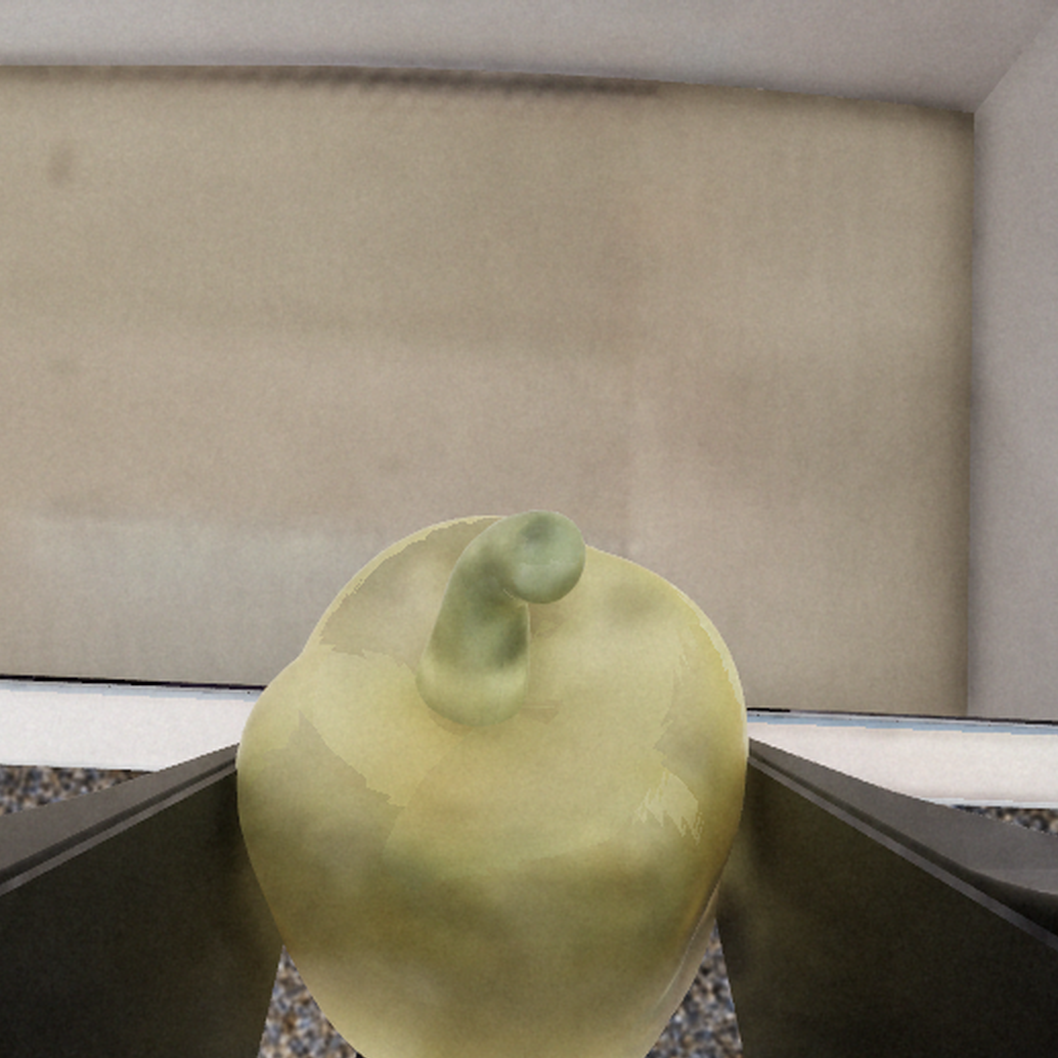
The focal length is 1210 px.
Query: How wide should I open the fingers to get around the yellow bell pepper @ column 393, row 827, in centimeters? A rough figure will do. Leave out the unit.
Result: 5
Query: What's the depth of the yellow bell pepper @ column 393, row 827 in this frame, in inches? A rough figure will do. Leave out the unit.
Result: 3
